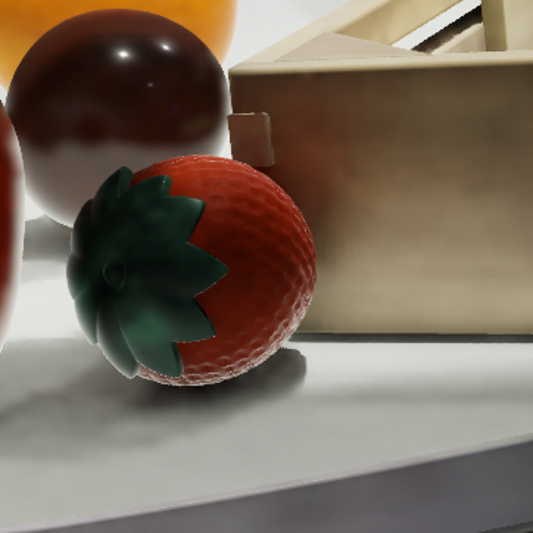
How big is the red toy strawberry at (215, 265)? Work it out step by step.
Real span ≈ 4.6 cm
Opposite edges: (69, 291), (315, 249)
Apparent span = √((315 − 69)² + (291 − 249)²) = 250 px
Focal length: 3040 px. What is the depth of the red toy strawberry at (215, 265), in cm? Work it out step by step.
Distance = focal length × real span / apparent span = 3040 × 4.6 / 250 = 55.9 cm
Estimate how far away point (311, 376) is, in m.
0.57
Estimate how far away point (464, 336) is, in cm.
58.1
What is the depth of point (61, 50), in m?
0.68
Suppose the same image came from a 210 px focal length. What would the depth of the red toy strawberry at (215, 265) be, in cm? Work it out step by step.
Distance = focal length × real span / apparent span = 210 × 4.6 / 250 = 3.9 cm
